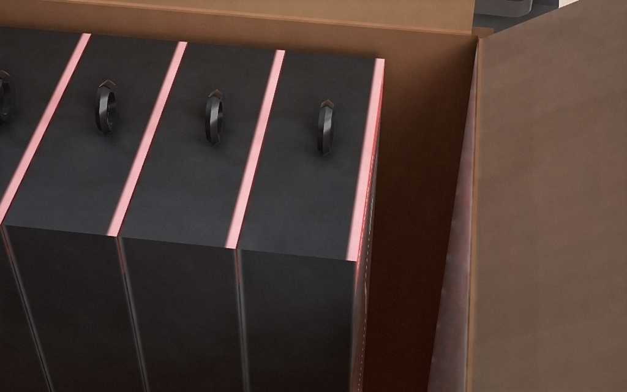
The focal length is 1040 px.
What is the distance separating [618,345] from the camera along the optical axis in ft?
0.63

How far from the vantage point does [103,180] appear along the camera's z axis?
255 millimetres

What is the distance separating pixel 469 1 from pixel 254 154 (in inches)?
2.96

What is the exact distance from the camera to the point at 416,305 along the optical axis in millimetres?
372

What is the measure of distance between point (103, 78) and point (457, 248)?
0.11 meters

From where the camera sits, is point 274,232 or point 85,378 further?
point 85,378

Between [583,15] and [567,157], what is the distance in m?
0.05

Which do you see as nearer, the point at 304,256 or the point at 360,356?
the point at 304,256

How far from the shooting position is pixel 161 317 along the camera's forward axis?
0.857ft

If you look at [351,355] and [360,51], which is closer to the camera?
[351,355]

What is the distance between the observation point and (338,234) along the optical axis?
0.24 m

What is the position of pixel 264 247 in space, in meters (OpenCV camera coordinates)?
(-0.011, 0.012, 0.239)

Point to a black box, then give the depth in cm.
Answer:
(307, 290), 24.6 cm

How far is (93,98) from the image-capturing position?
0.909 ft

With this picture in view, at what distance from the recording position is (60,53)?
0.954 feet

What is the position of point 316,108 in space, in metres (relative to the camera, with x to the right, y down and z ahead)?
(0.001, -0.023, 0.274)

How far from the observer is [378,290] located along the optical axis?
0.37 metres

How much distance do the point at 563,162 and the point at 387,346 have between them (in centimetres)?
17.2
